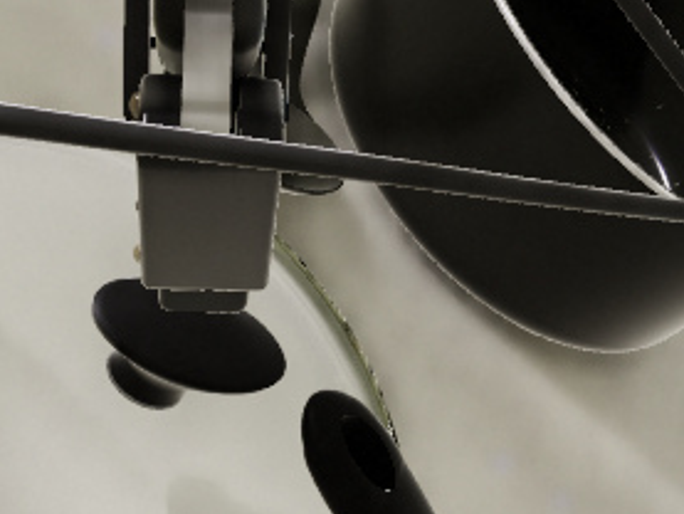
Camera-to-pixel (663, 324) range? No need to be exact. Say it as you would aloud. Sixty-three centimetres.
Nearer to camera: the small black saucepan located at (351, 455), or pixel (601, 275)? The small black saucepan located at (351, 455).
Can you tell how far pixel (287, 65) is from the camera? No need to be exact. Say it as you would aloud. Thirty-two centimetres.
Next: pixel (408, 362) or pixel (201, 297), which is closer to the camera? Pixel (201, 297).
How far are the small black saucepan located at (351, 455) and pixel (408, 362) from each other? No need to be exact. Say it as you would aloud. Eighteen centimetres.
depth from camera for pixel (13, 35)
No need to be exact. Say it as you would aloud. Fifty-four centimetres.
Let me check the distance from pixel (13, 35) to pixel (495, 352). No need to be exact. Say it as you would aloud. Twenty-three centimetres.
Tell me the distance from the viewpoint to pixel (495, 352). No need to be exact. Say it as you would aloud. Sixty-one centimetres.
